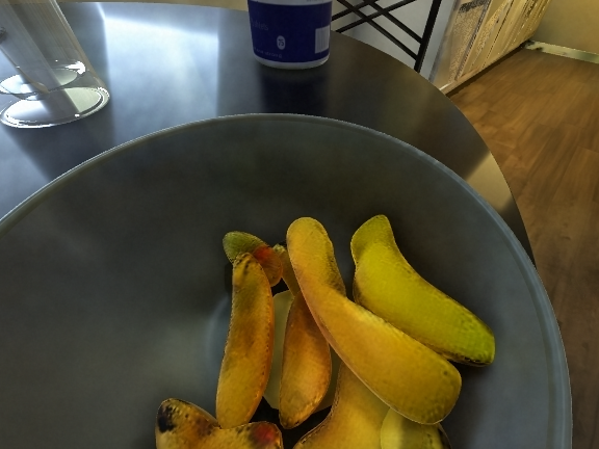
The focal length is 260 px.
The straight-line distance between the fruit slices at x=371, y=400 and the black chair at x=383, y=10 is 1091 millimeters.
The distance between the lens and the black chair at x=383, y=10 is 831 millimeters.
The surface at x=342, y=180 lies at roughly 125 millimeters from the camera.
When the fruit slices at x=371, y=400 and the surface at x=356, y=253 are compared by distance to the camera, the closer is the fruit slices at x=371, y=400.
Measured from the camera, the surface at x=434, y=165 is 89 millimeters away.
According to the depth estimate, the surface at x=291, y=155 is 126 millimeters from the camera.
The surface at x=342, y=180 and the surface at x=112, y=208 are 95 millimeters apart.
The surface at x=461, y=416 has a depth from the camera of 66 millimeters.
